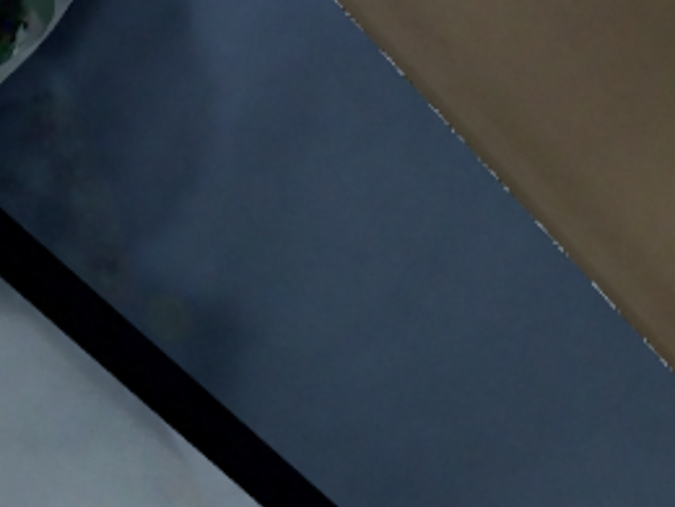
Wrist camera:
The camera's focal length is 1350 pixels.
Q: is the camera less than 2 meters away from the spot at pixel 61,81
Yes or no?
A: Yes
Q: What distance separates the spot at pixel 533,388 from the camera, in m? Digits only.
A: 1.336
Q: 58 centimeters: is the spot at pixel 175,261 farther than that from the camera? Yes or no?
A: Yes
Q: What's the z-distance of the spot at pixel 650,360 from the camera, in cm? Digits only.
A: 130.4
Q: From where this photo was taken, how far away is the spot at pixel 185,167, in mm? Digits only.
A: 1322
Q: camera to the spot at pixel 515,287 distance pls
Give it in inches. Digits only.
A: 51.3
